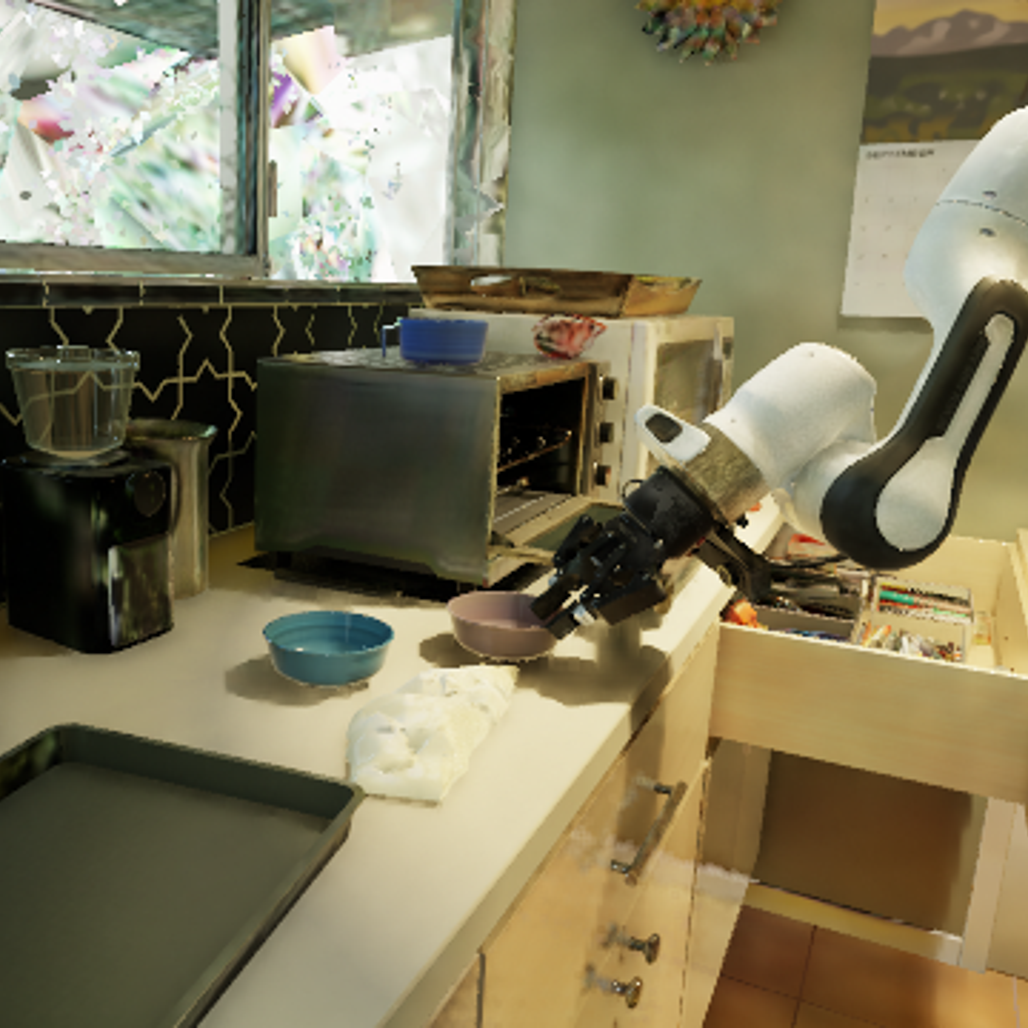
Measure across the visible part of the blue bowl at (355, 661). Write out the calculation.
Actual size ≈ 10.3 cm
Edge pixels: (269, 649), (388, 649)
Size in pixels = 388 − 269 = 119 px
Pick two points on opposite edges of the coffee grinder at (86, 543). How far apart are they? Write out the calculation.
Actual size ≈ 28.9 cm
Edge pixels: (81, 345), (90, 653)
Size in pixels = √((90 − 81)² + (653 − 345)²) = 308 px
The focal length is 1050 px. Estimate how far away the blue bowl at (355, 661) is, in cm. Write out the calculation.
Depth = focal length × actual size / size in pixels = 1050 × 10.3 / 119 = 90.9 cm
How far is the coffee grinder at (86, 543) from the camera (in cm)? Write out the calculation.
Depth = focal length × actual size / size in pixels = 1050 × 28.9 / 308 = 98.5 cm
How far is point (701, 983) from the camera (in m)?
1.602
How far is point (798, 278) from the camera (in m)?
1.966
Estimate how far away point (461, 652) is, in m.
1.016
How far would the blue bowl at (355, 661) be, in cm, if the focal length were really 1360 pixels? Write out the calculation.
Depth = focal length × actual size / size in pixels = 1360 × 10.3 / 119 = 117.7 cm
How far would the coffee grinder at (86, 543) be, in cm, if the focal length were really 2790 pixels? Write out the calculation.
Depth = focal length × actual size / size in pixels = 2790 × 28.9 / 308 = 261.8 cm
